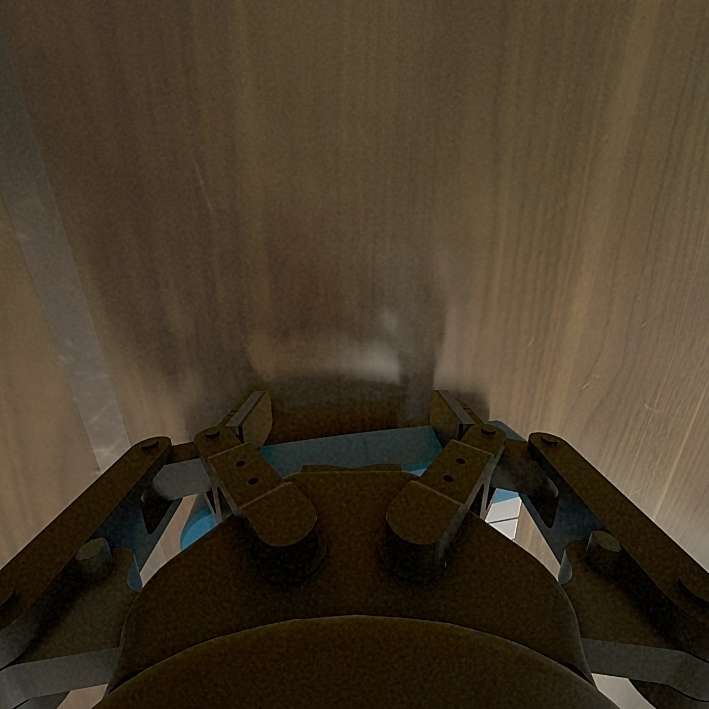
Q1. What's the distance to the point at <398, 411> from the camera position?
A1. Roughly 15.9 centimeters from the viewpoint.

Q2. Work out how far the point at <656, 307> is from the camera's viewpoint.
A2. Roughly 16.2 centimeters.

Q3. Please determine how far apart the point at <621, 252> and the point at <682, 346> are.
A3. It comes to 8.2 centimeters.

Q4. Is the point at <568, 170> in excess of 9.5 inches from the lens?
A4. No

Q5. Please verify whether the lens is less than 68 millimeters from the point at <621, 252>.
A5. No

